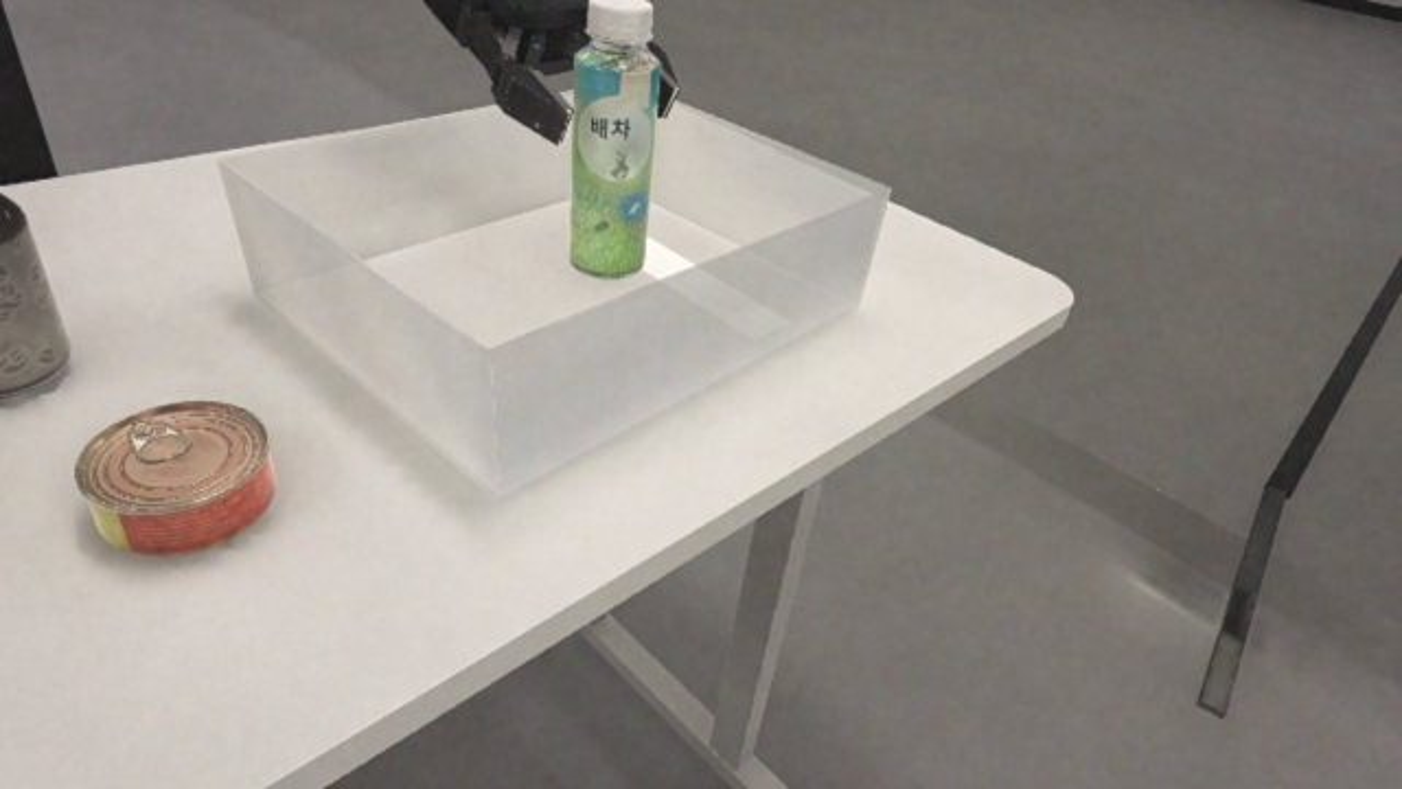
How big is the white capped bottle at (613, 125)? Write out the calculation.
Actual size ~ 16.4 cm
Edges: (602, 278), (620, 31)
Size in pixels = sqrt((620 - 602)**2 + (278 - 31)**2) = 248 px
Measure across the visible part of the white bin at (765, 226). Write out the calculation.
Actual size ~ 36.9 cm
Edges: (308, 339), (880, 232)
Size in pixels = sqrt((880 - 308)**2 + (339 - 232)**2) = 582 px
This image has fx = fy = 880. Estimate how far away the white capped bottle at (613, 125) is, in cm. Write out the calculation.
Distance from the camera = focal length * actual size / size in pixels = 880 * 16.4 / 248 = 58.2 cm
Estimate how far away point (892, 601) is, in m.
1.475
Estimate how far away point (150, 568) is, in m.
0.386
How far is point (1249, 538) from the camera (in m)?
1.691
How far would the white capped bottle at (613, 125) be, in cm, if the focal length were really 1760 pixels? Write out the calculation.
Distance from the camera = focal length * actual size / size in pixels = 1760 * 16.4 / 248 = 116.4 cm
